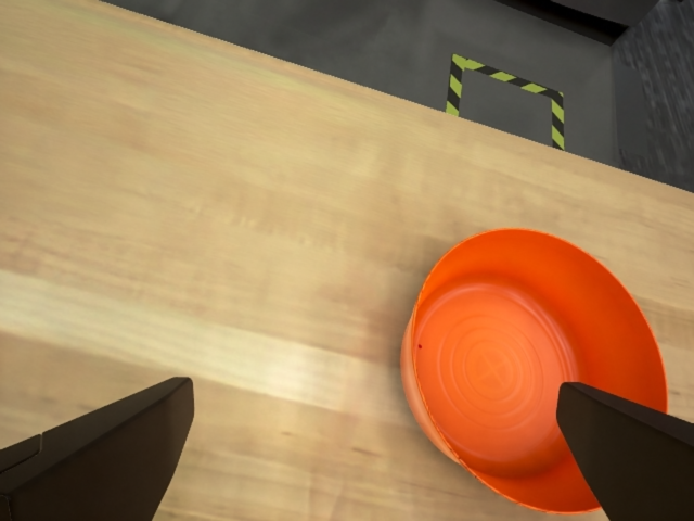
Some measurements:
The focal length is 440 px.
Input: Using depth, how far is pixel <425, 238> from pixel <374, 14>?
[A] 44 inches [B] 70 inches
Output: [B]
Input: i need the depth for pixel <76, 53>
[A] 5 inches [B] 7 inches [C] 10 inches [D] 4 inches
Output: [C]
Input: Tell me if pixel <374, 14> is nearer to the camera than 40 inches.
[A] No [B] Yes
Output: [A]
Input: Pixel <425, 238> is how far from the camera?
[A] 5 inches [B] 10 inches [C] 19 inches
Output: [B]
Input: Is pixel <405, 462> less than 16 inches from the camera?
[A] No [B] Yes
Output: [B]
